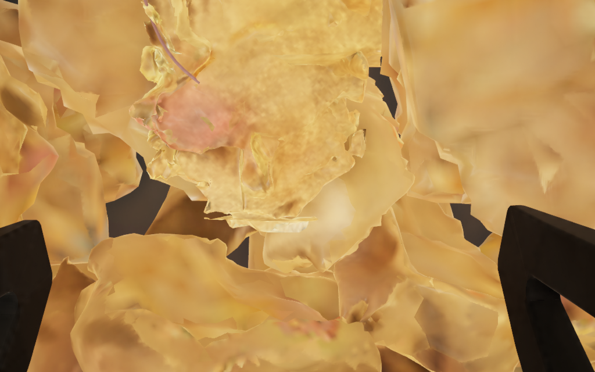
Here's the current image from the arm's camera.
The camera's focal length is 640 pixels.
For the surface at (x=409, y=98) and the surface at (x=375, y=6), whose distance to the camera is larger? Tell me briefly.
That's the surface at (x=409, y=98).
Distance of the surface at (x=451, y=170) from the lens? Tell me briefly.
It's roughly 9.2 in from the lens.
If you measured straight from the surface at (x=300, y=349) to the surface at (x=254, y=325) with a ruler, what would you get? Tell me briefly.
Somewhere around 0.8 in.
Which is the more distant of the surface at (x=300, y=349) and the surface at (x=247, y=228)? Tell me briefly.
I think the surface at (x=247, y=228).
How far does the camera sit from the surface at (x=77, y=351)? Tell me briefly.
It's about 8.5 in away.
